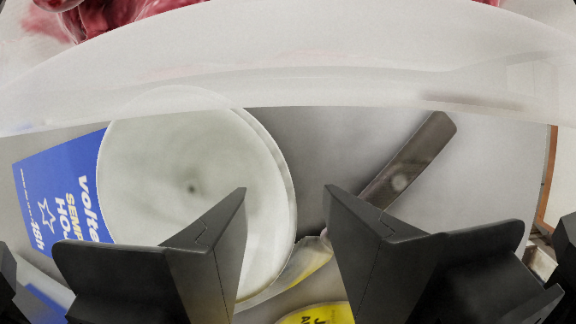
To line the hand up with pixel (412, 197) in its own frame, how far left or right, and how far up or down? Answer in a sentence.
You'd move 7.7 centimetres right and 1.1 centimetres down.
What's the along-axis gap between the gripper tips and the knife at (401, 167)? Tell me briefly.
Looks like 1.4 centimetres.
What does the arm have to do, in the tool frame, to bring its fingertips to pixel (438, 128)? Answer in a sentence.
Shift 8.1 centimetres right, 3.1 centimetres up and 1.4 centimetres forward.
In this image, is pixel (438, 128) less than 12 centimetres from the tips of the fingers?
yes
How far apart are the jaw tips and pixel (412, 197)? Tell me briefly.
About 8.0 centimetres.
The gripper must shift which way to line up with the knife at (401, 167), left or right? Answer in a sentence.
I'm going with right.
